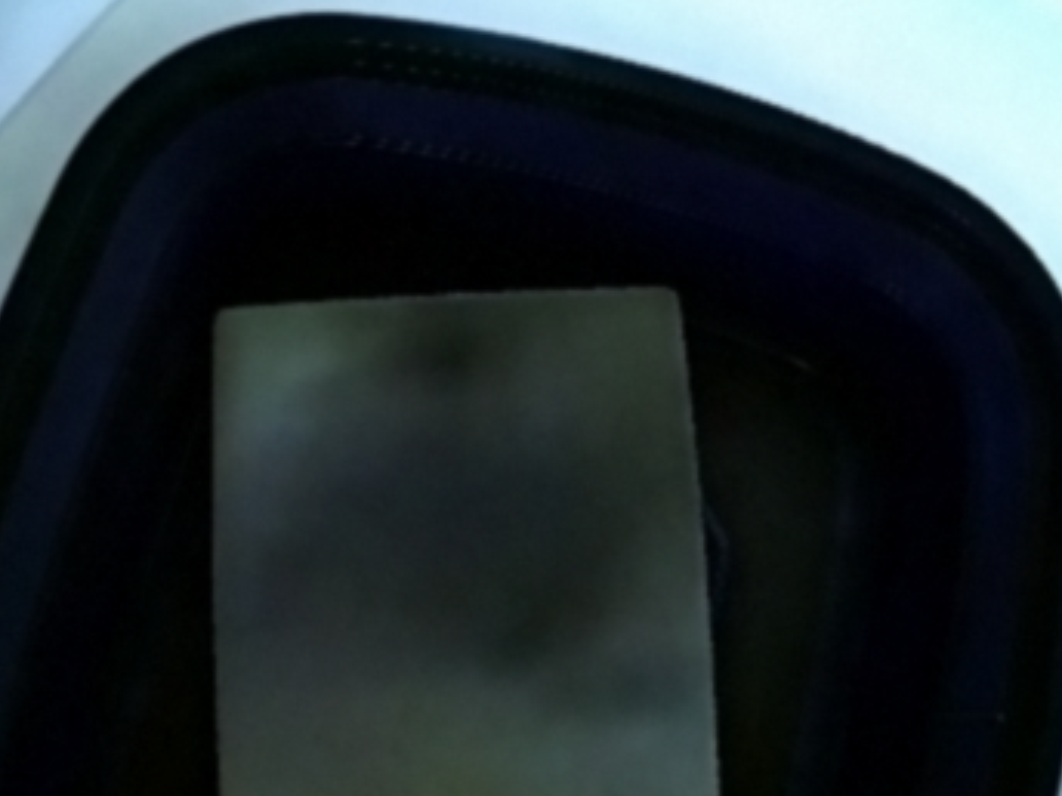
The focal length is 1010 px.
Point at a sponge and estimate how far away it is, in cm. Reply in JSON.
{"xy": [362, 501], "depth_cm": 13.5}
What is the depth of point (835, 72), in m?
0.175
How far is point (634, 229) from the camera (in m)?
0.145
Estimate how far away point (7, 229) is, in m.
0.172
